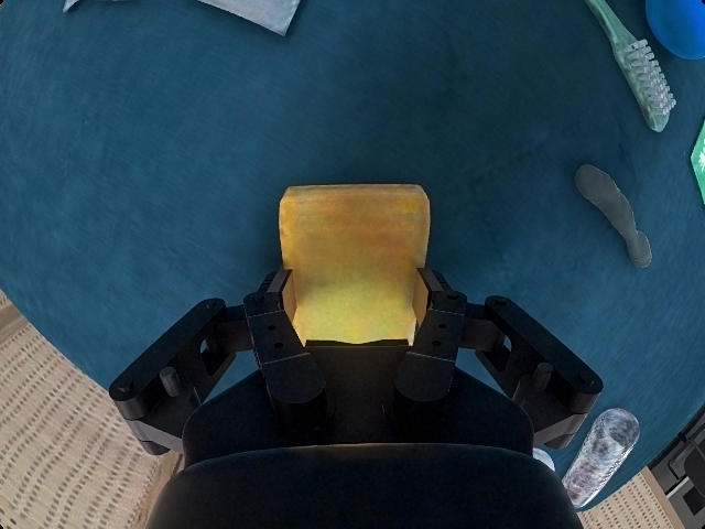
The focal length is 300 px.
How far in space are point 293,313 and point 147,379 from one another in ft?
0.266

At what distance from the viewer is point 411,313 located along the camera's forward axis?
153 mm

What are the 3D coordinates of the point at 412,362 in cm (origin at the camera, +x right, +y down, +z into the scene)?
(1.4, 2.2, 6.5)

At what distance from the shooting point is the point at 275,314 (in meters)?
0.090

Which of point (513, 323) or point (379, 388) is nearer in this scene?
point (379, 388)

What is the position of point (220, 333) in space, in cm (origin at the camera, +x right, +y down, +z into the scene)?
(-4.9, 2.6, 10.3)

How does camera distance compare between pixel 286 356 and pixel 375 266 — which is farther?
pixel 375 266

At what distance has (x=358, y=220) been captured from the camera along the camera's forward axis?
0.435 ft

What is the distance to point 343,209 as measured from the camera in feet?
0.435

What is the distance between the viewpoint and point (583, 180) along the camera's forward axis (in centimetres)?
13.2

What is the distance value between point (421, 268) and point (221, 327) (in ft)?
0.300

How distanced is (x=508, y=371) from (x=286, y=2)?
18.1 centimetres

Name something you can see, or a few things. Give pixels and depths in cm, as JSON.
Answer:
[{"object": "clear plastic bottle", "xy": [607, 455], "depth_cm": 19.0}, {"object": "grey stick", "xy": [614, 206], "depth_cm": 13.3}, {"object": "mint green brush", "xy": [652, 100], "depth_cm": 11.0}]

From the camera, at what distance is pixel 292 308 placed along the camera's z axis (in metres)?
0.138

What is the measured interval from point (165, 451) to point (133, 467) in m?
0.521

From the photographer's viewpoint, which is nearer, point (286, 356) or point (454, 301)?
point (286, 356)

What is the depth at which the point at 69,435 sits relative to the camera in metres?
0.299

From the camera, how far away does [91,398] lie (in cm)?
39.0
